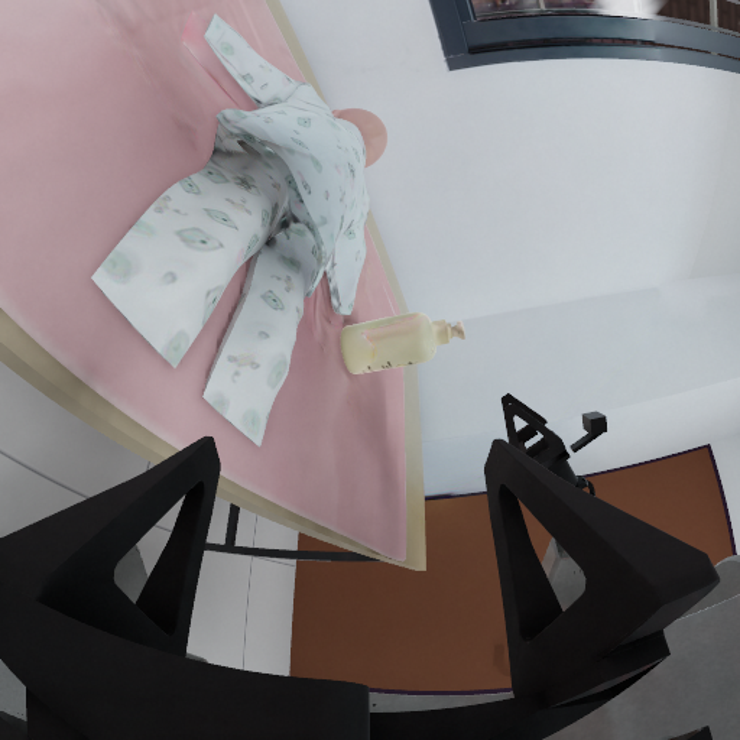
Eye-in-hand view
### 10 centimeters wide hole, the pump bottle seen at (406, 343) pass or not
yes

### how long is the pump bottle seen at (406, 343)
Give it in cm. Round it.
13 centimeters

